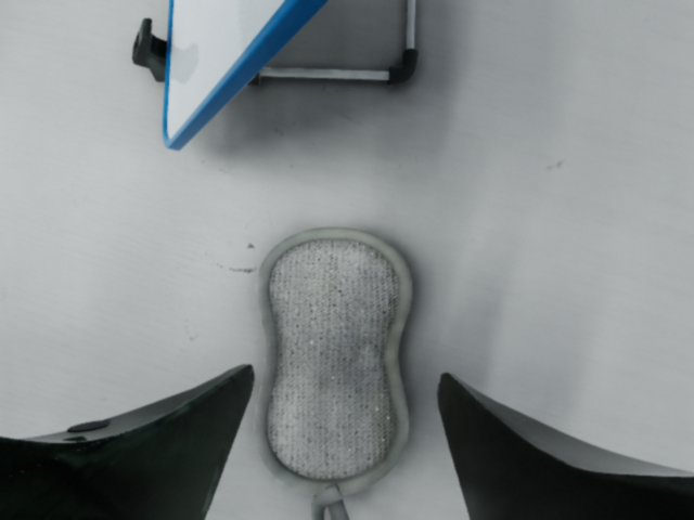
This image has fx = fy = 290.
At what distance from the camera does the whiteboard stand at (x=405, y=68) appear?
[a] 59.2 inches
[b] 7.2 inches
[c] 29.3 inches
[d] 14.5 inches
[b] 7.2 inches
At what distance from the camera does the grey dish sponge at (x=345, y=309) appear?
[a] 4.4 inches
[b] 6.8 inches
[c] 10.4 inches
[b] 6.8 inches
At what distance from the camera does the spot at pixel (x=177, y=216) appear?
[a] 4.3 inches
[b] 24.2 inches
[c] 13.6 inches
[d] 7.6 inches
[d] 7.6 inches
